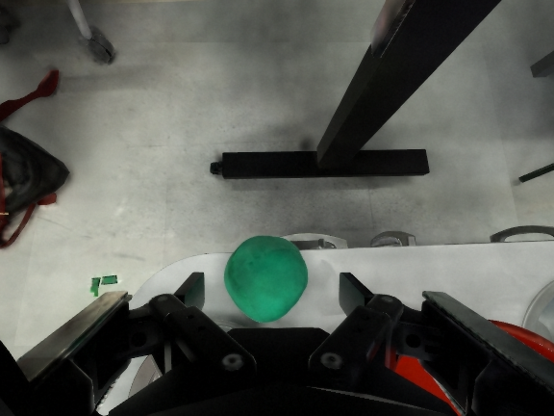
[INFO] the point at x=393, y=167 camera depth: 64 cm.
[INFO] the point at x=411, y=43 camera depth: 27 cm.
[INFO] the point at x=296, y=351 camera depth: 7 cm.
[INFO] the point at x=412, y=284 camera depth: 22 cm.
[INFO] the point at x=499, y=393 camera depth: 6 cm.
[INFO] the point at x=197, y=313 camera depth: 8 cm.
